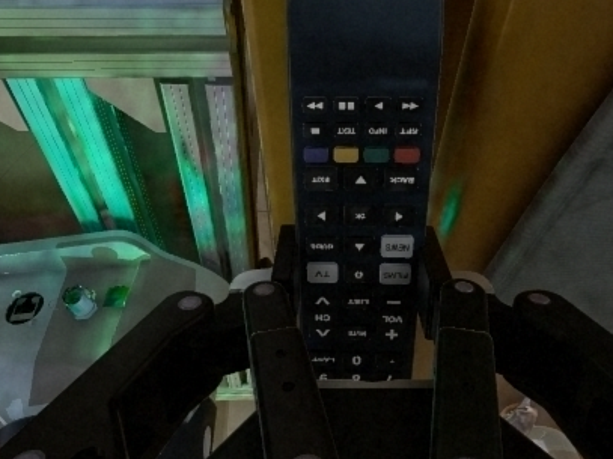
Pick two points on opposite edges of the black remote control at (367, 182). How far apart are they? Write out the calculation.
Actual size: about 4.2 cm
Opposite edges: (292, 182), (430, 182)
Size in the image = 430 - 292 = 138 px
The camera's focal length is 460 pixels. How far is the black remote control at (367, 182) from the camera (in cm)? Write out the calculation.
Depth = focal length * actual size / size in the image = 460 * 4.2 / 138 = 14.0 cm
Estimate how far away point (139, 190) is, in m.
0.324
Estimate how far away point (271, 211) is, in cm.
26.1
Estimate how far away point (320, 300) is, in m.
0.159
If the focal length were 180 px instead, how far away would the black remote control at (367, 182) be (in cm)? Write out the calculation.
Depth = focal length * actual size / size in the image = 180 * 4.2 / 138 = 5.5 cm
